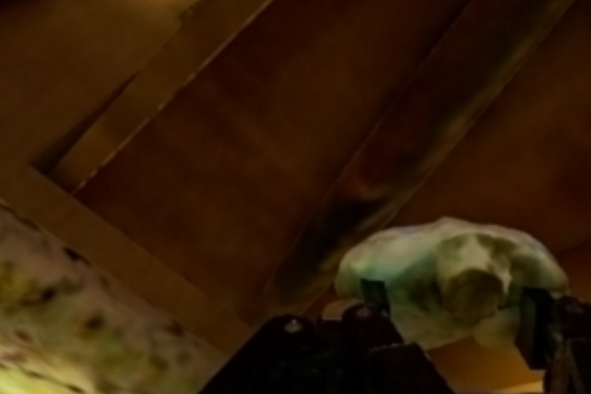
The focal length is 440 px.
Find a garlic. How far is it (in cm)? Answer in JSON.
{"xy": [432, 270], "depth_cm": 13.6}
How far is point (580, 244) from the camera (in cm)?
29.1
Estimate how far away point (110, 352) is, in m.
0.147
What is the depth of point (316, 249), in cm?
28.0
